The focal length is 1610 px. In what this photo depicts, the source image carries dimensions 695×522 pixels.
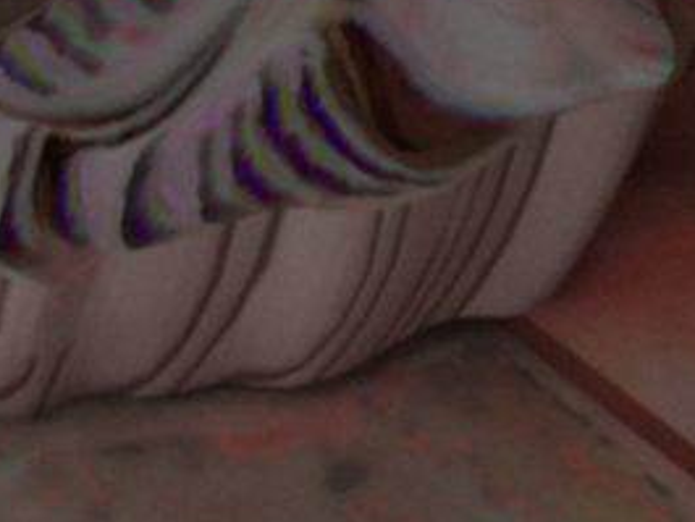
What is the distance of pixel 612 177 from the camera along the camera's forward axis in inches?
37.39

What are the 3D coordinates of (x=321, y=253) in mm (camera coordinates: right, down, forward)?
(-15, -4, 890)

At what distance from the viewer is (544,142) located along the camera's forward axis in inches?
36.72

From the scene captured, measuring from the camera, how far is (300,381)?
945mm

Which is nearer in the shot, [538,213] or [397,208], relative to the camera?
[397,208]

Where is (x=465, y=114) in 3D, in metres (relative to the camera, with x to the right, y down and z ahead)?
(0.068, -0.085, 0.935)

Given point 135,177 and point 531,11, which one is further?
point 531,11

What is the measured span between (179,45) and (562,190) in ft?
0.815

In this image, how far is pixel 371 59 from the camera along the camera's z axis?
3.081 feet

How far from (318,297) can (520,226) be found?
13.6 centimetres

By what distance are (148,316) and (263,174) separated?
103mm

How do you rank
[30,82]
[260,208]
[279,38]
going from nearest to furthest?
1. [260,208]
2. [279,38]
3. [30,82]

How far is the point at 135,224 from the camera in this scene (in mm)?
890

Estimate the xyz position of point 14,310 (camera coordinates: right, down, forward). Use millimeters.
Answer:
(-181, 27, 867)

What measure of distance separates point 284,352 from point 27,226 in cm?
16.5

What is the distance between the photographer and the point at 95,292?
88.7 centimetres

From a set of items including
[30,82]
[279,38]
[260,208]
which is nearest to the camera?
[260,208]

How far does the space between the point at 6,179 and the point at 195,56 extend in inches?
6.25

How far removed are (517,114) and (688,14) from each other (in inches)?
12.62

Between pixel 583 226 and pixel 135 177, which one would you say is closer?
pixel 135 177

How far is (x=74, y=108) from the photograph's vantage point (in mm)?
990

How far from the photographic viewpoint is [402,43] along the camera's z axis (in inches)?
37.25

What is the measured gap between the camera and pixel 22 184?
884mm
